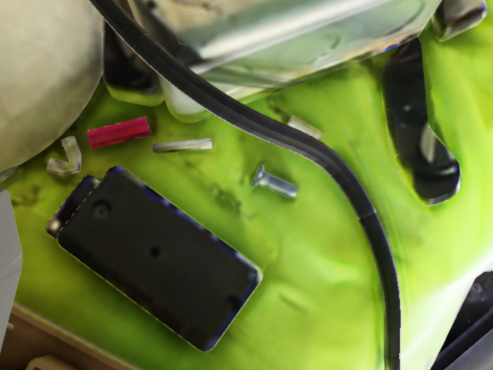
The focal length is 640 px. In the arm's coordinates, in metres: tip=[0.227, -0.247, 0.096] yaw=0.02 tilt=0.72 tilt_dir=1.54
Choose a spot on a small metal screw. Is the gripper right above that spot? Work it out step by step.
Small metal screw: pixel (273, 182)
Spot straight below the gripper: (257, 271)
Offset right in the picture ≈ 0.006 m
Offset up in the picture ≈ 0.030 m
Picture right, in the arm's axes = (cos(yaw), sin(yaw)) = (cos(0.02), sin(0.02)) = (1.000, 0.020)
Picture up, in the arm's axes = (-sin(yaw), cos(yaw)) = (-0.020, 1.000)
Move = offset right × picture right + offset up × picture up = 0.006 × (1.000, 0.020) + 0.030 × (-0.020, 1.000) = (0.005, 0.030) m
Goal = tip + move = (0.227, -0.247) + (0.005, 0.030) = (0.232, -0.217) m
Length of the move = √(0.005² + 0.030²) = 0.030 m
Lined up (within 0.02 m)? 0.030 ≥ 0.02, so no
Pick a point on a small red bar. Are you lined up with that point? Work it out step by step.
Small red bar: pixel (127, 130)
Spot straight below the gripper: (257, 271)
Offset right in the picture ≈ -0.044 m
Offset up in the picture ≈ 0.047 m
Picture right, in the arm's axes = (cos(yaw), sin(yaw)) = (cos(0.02), sin(0.02)) = (1.000, 0.020)
Picture up, in the arm's axes = (-sin(yaw), cos(yaw)) = (-0.020, 1.000)
Move = offset right × picture right + offset up × picture up = -0.044 × (1.000, 0.020) + 0.047 × (-0.020, 1.000) = (-0.045, 0.046) m
Goal = tip + move = (0.227, -0.247) + (-0.045, 0.046) = (0.182, -0.201) m
Length of the move = √((-0.045)² + 0.046²) = 0.064 m
Lined up (within 0.02 m)? 0.064 ≥ 0.02, so no
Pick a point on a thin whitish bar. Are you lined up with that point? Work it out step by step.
Thin whitish bar: pixel (199, 146)
Spot straight below the gripper: (257, 271)
Offset right in the picture ≈ -0.020 m
Offset up in the picture ≈ 0.042 m
Picture right, in the arm's axes = (cos(yaw), sin(yaw)) = (cos(0.02), sin(0.02)) = (1.000, 0.020)
Picture up, in the arm's axes = (-sin(yaw), cos(yaw)) = (-0.020, 1.000)
Move = offset right × picture right + offset up × picture up = -0.020 × (1.000, 0.020) + 0.042 × (-0.020, 1.000) = (-0.021, 0.042) m
Goal = tip + move = (0.227, -0.247) + (-0.021, 0.042) = (0.206, -0.205) m
Length of the move = √((-0.021)² + 0.042²) = 0.047 m
Lined up (within 0.02 m)? 0.047 ≥ 0.02, so no
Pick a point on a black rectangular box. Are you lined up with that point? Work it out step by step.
Black rectangular box: pixel (112, 229)
Spot straight below the gripper: (257, 271)
Offset right in the picture ≈ -0.046 m
Offset up in the picture ≈ 0.011 m
Picture right, in the arm's axes = (cos(yaw), sin(yaw)) = (cos(0.02), sin(0.02)) = (1.000, 0.020)
Picture up, in the arm's axes = (-sin(yaw), cos(yaw)) = (-0.020, 1.000)
Move = offset right × picture right + offset up × picture up = -0.046 × (1.000, 0.020) + 0.011 × (-0.020, 1.000) = (-0.046, 0.010) m
Goal = tip + move = (0.227, -0.247) + (-0.046, 0.010) = (0.181, -0.237) m
Length of the move = √((-0.046)² + 0.010²) = 0.047 m
Lined up (within 0.02 m)? 0.047 ≥ 0.02, so no
